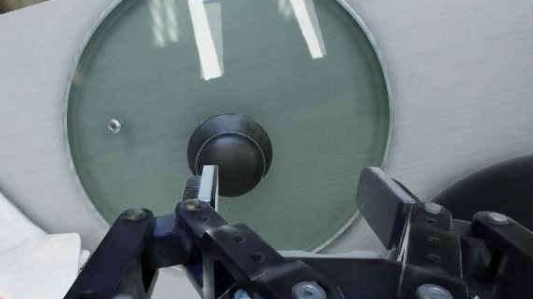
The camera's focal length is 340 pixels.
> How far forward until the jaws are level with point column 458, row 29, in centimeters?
10.7 centimeters
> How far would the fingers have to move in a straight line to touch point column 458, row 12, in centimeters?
18.3 centimeters
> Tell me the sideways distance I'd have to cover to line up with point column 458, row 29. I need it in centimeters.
right by 13.2 centimeters
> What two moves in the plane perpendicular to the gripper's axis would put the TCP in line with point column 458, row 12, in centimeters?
right by 12.9 centimeters, up by 7.3 centimeters
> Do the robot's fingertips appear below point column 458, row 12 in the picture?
yes
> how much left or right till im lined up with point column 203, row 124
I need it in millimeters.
left by 44 millimeters
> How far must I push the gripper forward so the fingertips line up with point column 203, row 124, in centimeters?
7.1 centimeters
